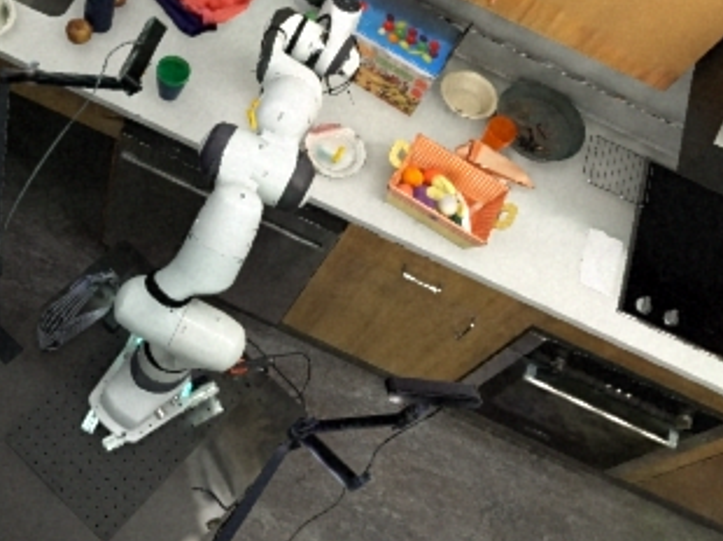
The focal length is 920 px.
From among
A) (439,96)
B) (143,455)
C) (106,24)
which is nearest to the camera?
(143,455)

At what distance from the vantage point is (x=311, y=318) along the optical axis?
2.775 metres

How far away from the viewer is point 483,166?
7.609ft

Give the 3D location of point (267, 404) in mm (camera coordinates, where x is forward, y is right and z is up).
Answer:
(2082, -215, -299)

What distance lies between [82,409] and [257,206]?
68.2 cm

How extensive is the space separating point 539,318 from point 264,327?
37.93 inches

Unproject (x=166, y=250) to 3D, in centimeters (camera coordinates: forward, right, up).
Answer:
(265.8, -57.3, 5.9)

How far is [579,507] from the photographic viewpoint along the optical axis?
3.066 m

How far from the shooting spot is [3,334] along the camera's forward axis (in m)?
1.946

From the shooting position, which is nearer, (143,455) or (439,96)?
(143,455)

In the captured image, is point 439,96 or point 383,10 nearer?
point 383,10

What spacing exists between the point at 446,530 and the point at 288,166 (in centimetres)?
165.2

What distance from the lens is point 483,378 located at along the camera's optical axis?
2689mm

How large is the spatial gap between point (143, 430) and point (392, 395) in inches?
23.56

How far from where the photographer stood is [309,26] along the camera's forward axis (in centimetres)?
185.9

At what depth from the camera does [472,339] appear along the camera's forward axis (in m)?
2.571

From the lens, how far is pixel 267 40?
1783 mm
